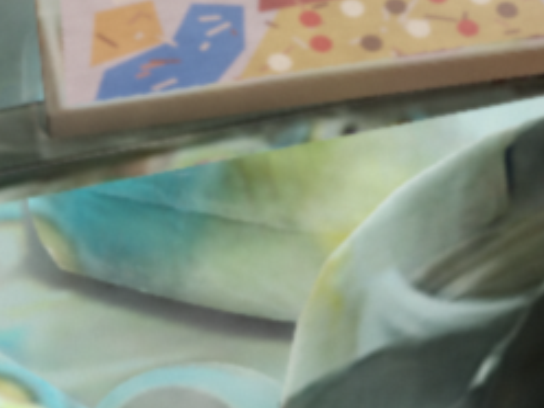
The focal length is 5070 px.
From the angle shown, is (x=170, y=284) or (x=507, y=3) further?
(x=170, y=284)

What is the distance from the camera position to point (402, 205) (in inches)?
47.78

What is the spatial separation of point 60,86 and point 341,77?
5.3 cm

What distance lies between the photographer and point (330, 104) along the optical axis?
95.9 cm

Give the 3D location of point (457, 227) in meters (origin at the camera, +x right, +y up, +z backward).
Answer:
(0.043, -0.005, -1.187)

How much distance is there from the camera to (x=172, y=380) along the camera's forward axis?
1280 millimetres

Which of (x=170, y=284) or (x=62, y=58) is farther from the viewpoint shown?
(x=170, y=284)

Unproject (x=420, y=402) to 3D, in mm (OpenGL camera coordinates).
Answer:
(34, -46, -1172)

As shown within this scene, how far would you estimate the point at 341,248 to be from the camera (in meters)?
1.234

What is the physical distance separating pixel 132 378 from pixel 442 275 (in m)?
0.127

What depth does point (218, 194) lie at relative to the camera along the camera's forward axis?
129.1cm

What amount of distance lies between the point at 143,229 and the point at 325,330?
9.8 centimetres

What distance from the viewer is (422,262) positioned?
1.194 meters

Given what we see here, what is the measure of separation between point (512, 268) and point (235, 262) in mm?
166

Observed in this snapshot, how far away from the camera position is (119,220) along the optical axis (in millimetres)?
1313

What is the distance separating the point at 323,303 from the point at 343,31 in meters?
0.275

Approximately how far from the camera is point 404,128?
129.4cm

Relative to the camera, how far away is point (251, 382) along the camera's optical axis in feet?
4.194

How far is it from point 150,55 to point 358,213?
0.335 m

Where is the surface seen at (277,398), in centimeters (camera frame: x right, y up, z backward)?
(0.1, -4.9, -127.4)
